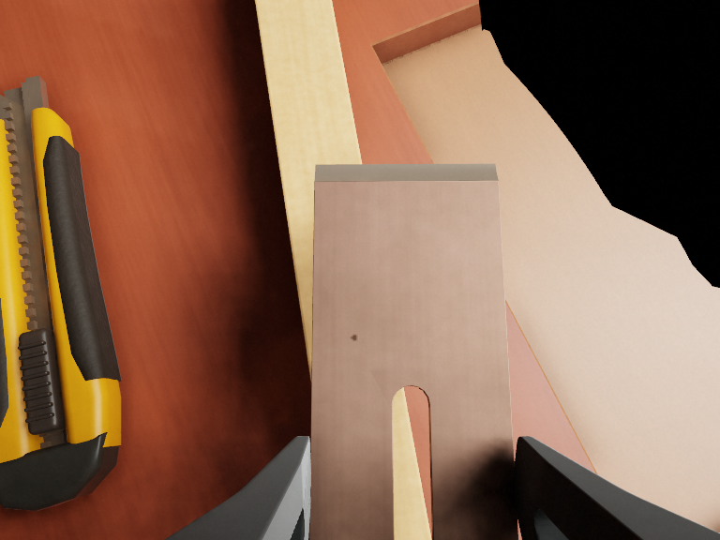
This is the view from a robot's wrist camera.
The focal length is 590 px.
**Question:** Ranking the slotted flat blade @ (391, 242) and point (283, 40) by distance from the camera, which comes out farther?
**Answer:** Point (283, 40)

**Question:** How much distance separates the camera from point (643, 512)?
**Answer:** 8.0 centimetres

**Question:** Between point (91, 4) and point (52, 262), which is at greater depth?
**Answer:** Point (91, 4)

